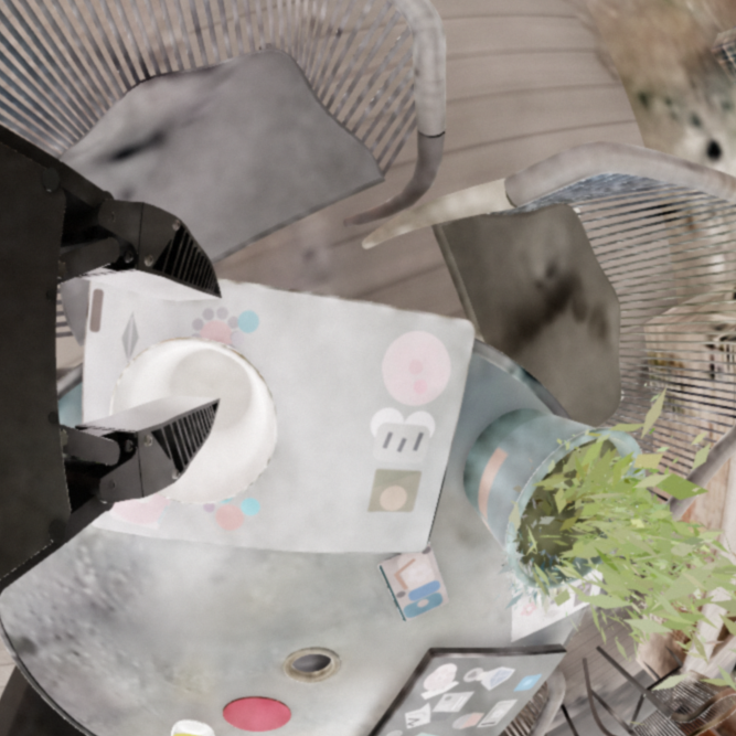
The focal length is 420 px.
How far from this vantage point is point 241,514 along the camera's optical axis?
31.8 centimetres

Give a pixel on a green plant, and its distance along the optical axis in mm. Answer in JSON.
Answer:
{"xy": [535, 481], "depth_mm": 272}

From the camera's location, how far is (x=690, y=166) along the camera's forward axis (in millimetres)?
396

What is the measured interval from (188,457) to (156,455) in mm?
22

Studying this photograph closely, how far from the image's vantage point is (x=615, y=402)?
2.610 ft

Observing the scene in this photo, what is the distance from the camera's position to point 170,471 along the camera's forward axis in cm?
13.5

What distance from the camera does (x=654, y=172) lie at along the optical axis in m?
0.39

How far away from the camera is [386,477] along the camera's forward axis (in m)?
0.34

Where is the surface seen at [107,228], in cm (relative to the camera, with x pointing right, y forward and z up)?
(-7.2, 9.8, 3.9)

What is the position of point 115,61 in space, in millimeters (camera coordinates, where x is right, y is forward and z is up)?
(-364, 425, 446)

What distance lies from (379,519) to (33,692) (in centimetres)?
65.0

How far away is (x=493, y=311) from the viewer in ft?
2.26

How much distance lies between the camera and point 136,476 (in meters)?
0.12

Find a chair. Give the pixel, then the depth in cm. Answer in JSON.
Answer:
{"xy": [178, 129], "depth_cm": 51.9}

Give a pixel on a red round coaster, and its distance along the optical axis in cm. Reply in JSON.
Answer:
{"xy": [248, 706], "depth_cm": 38.6}

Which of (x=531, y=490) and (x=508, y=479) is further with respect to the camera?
(x=508, y=479)

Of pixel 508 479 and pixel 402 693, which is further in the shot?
pixel 402 693

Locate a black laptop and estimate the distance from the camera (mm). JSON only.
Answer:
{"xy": [459, 695], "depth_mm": 430}

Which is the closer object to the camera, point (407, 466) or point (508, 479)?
point (508, 479)

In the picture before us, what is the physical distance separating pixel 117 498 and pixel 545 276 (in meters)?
0.74

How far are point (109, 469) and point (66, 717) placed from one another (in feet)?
1.98
